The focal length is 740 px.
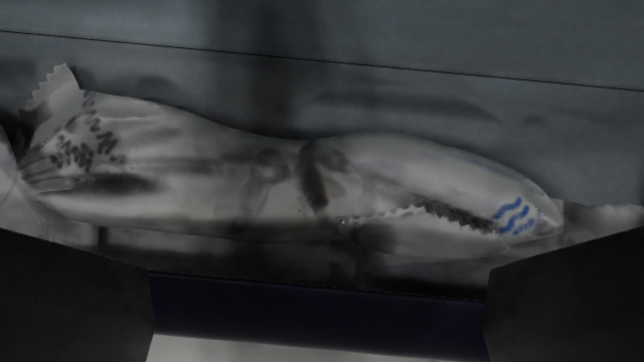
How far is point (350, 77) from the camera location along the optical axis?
0.496ft

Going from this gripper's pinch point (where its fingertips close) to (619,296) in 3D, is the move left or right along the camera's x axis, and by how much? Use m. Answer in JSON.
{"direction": "right", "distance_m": 0.027}

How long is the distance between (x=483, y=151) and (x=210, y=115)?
0.057 meters

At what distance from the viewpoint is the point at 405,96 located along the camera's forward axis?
0.498ft

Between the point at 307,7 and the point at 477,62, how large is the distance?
0.036 metres

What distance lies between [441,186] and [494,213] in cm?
1.2

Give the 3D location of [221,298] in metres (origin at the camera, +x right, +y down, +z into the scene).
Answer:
(-0.018, 0.021, 0.133)

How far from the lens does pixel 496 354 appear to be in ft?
0.347

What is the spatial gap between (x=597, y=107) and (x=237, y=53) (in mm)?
74

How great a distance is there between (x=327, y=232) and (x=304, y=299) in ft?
0.066

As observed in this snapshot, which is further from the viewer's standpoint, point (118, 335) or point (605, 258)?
point (118, 335)

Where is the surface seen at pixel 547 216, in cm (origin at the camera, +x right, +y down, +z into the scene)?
(4.5, 0.7, 14.7)

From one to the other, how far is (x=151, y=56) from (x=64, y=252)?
0.267 feet

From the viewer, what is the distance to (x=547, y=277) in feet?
0.273

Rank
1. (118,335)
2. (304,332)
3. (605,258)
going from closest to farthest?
(605,258) < (118,335) < (304,332)

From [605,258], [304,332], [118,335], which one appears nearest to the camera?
[605,258]

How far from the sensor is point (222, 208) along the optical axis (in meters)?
0.143

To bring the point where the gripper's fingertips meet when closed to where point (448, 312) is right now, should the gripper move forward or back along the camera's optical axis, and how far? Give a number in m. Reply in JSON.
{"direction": "forward", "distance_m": 0.019}

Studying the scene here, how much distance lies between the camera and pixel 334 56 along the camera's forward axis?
0.150 metres

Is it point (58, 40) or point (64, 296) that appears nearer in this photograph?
point (64, 296)

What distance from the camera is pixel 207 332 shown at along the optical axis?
13.9 centimetres

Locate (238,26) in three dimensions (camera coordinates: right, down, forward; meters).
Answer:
(-0.017, -0.031, 0.151)

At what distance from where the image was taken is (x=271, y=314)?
13.5cm

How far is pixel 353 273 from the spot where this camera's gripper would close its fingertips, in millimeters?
40

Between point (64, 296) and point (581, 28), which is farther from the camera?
point (581, 28)

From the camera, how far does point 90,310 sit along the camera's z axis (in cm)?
8.5

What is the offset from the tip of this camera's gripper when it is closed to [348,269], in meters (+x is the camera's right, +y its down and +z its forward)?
(0.006, 0.001, 0.039)
